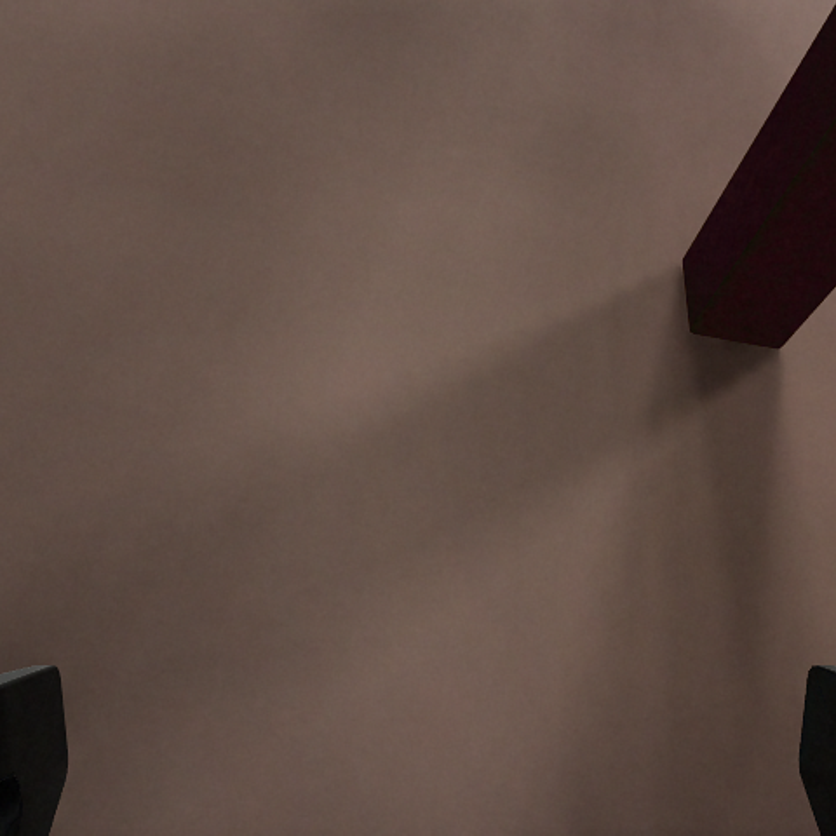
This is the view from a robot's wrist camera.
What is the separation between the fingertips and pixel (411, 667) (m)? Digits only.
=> 0.119
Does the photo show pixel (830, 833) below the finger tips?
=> yes
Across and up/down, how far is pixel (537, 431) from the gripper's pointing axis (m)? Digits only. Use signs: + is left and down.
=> -0.031, 0.011
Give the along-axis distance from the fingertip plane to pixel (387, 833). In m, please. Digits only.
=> 0.080
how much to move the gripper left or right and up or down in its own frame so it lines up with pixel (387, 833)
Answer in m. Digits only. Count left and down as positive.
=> 0.008, 0.076
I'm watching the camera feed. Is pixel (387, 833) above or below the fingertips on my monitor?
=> below
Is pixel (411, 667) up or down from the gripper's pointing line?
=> down
